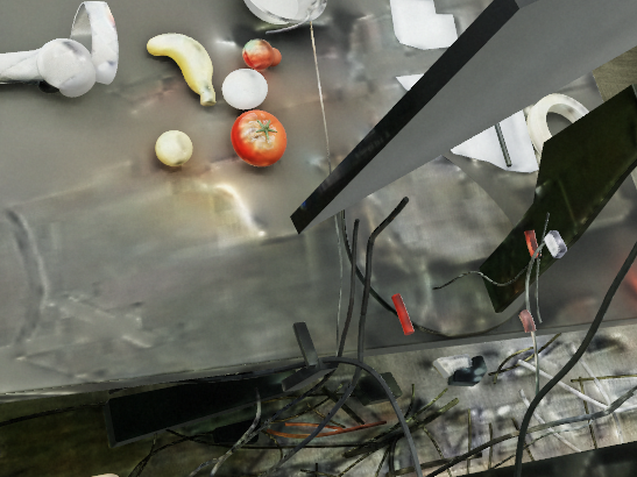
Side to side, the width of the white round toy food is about 0.05 m.
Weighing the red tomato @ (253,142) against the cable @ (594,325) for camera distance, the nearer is the cable.
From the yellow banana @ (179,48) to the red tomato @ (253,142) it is 0.13 m.
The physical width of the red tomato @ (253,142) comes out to 0.06 m.
